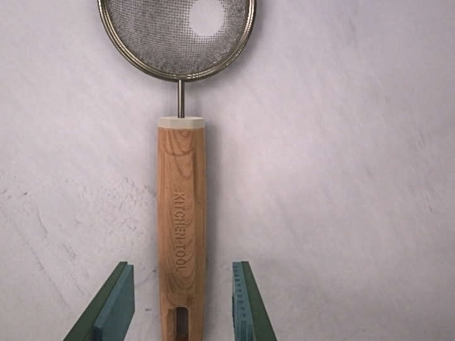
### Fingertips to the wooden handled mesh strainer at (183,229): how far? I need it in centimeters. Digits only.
2.5

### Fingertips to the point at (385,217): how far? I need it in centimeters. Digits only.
10.7

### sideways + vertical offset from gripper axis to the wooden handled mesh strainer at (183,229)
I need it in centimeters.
left: 0.1, then up: 2.4

